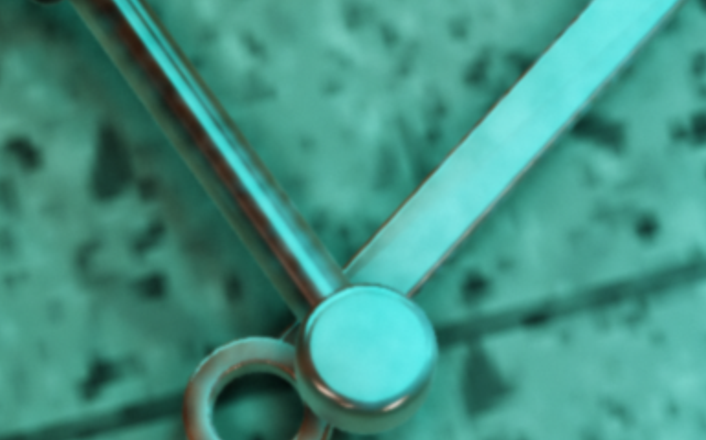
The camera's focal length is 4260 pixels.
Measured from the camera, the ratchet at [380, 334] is 30.5 inches away.
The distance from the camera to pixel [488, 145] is 31.5 inches.
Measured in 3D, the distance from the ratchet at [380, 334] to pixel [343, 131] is 2.0 inches.
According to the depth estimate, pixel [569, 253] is 31.5 inches from the camera.
